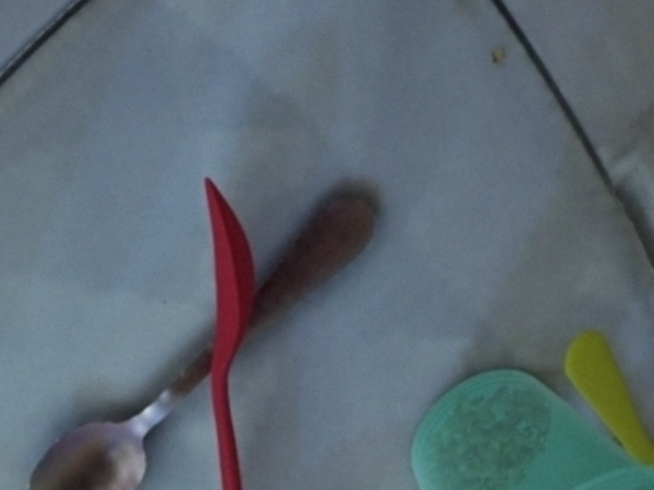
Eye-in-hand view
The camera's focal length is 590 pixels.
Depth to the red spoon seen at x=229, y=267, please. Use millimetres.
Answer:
186
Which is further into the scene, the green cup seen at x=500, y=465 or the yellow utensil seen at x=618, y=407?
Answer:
yellow utensil
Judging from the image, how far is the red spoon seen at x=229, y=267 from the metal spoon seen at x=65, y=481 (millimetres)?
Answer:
108
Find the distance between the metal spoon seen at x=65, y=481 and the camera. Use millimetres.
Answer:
197
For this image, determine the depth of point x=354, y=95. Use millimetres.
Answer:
185
